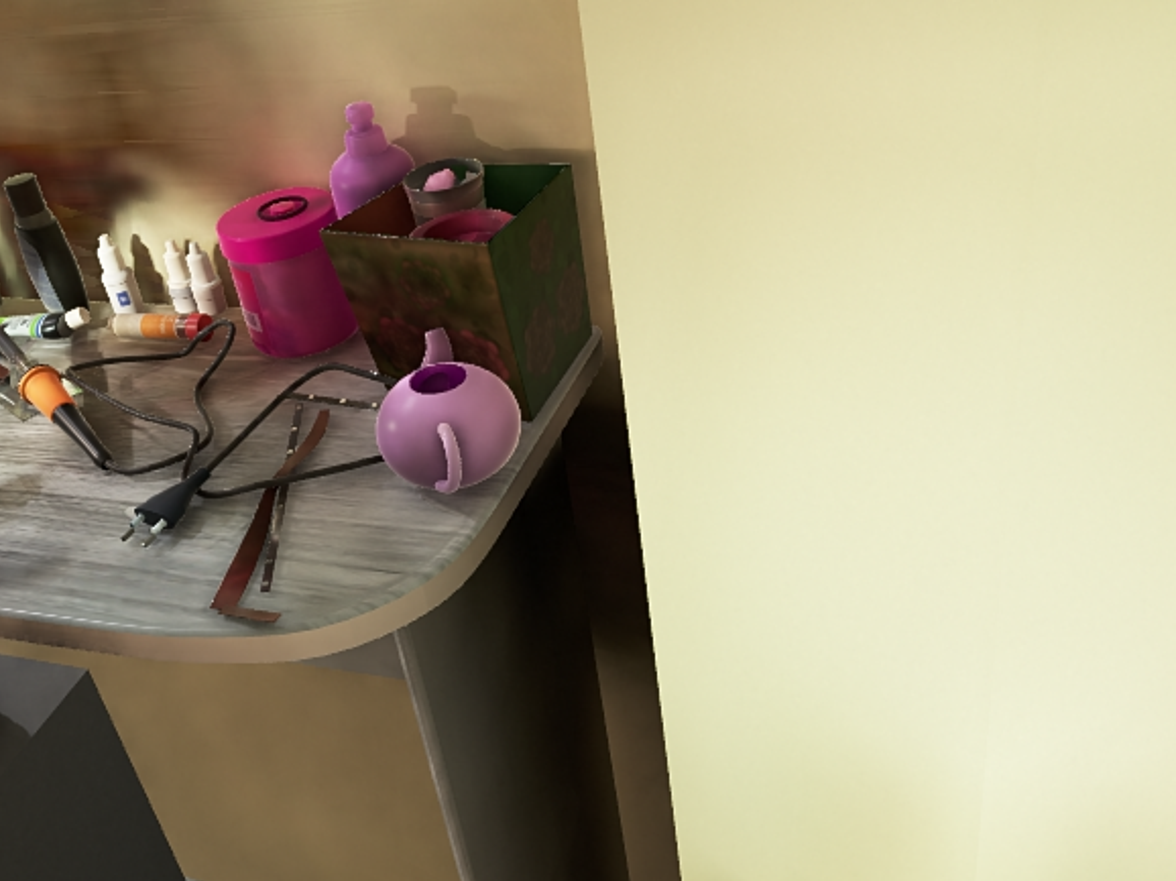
Input: I'm about to grab the purple toy teapot at (x=464, y=403). How wide is it?
Output: 8.1 cm
